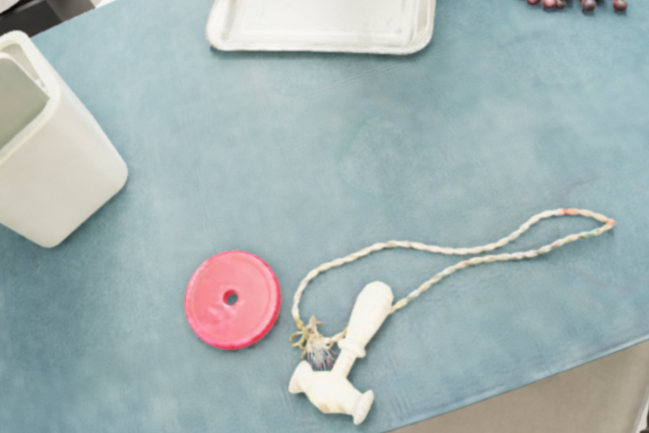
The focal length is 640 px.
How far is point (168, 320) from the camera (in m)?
0.60
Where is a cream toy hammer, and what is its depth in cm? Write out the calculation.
Pixel: (328, 394)
Endpoints: (321, 410), (384, 284)
Apparent size = √((384 - 321)² + (410 - 284)²) = 141 px
True size ≈ 12.5 cm
Depth = focal length × true size / apparent size = 640 × 12.5 / 141 = 56.7 cm
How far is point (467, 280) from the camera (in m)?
0.60
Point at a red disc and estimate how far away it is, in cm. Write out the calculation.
Pixel: (218, 285)
Endpoints: (233, 251), (233, 349)
Apparent size = 349 - 251 = 98 px
True size ≈ 9.6 cm
Depth = focal length × true size / apparent size = 640 × 9.6 / 98 = 62.7 cm
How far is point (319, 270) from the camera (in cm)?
60.0
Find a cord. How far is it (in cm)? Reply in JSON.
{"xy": [315, 346], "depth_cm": 57.9}
